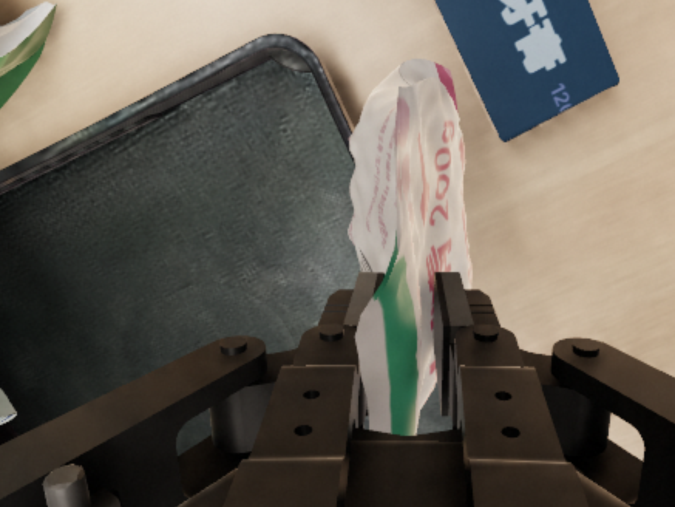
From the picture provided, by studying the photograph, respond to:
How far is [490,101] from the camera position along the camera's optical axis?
9.94 inches

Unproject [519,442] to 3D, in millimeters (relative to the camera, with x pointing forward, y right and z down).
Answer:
(75, 24, 24)

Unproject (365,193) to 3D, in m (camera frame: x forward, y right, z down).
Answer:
(0.194, 0.009, -0.019)

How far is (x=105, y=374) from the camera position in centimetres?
36.4

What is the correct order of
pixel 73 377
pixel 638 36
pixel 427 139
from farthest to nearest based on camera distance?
1. pixel 73 377
2. pixel 638 36
3. pixel 427 139

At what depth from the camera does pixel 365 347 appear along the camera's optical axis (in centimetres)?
9.8

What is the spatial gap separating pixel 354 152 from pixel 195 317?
178 millimetres

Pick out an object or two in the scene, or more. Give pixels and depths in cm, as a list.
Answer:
- white pink seasoning bag (396, 353): 10.3 cm
- dark blue box (546, 33): 24.1 cm

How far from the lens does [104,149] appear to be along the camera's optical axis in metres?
0.316

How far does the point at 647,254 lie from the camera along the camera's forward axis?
0.304m

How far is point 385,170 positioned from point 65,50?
0.212m

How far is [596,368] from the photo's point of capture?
0.333 feet

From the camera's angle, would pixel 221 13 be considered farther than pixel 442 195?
Yes

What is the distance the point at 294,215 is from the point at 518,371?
233 mm

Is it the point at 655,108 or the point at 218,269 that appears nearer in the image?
the point at 655,108

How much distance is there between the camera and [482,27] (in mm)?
243

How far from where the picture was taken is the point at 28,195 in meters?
0.330

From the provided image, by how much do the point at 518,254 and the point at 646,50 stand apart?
0.384 ft
